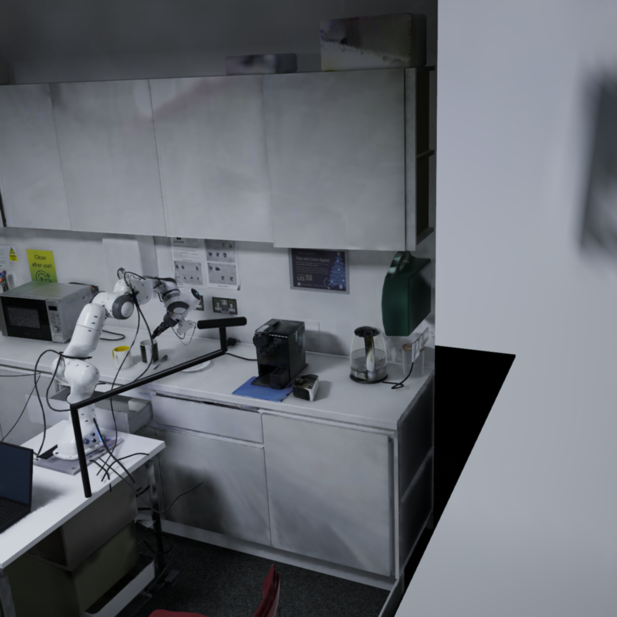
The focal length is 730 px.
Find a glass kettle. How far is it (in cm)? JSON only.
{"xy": [368, 342], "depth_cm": 323.4}
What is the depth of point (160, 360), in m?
3.723
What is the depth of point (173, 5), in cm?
343.6
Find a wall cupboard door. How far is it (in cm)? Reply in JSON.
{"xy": [122, 131], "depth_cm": 343.3}
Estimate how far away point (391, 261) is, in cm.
338.4
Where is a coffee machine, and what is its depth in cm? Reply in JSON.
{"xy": [275, 368], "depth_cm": 347.5}
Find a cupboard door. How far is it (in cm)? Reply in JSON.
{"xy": [323, 465], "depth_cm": 319.6}
